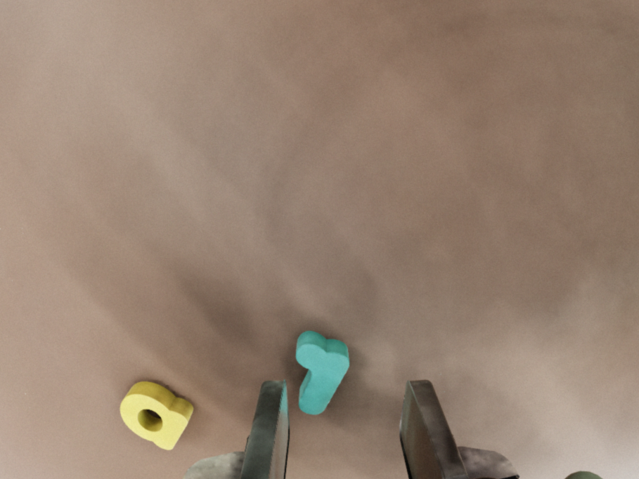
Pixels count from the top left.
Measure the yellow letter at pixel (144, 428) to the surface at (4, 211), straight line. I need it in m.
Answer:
0.097m.
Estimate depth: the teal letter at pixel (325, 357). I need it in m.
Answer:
0.102m.
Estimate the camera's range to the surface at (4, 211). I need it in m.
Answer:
0.099m.
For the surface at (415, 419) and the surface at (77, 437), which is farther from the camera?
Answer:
The surface at (77, 437).
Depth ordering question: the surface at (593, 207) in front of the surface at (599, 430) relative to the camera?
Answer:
Yes.
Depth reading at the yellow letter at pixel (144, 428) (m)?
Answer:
0.112m.
